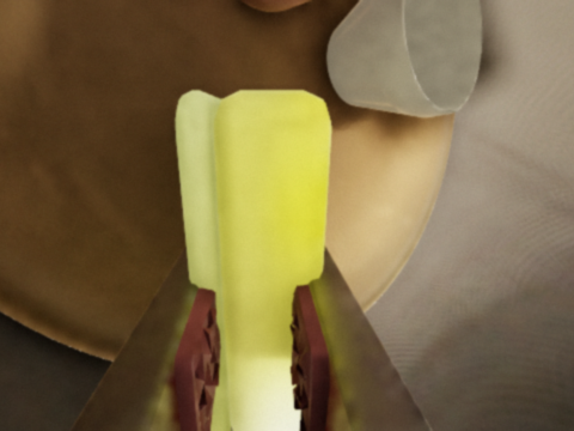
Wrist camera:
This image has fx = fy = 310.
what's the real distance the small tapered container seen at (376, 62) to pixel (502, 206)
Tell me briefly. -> Looks like 13.5 cm.
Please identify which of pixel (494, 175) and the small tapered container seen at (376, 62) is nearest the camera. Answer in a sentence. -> The small tapered container seen at (376, 62) is closer.
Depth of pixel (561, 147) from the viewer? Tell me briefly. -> Somewhere near 18.0 cm.
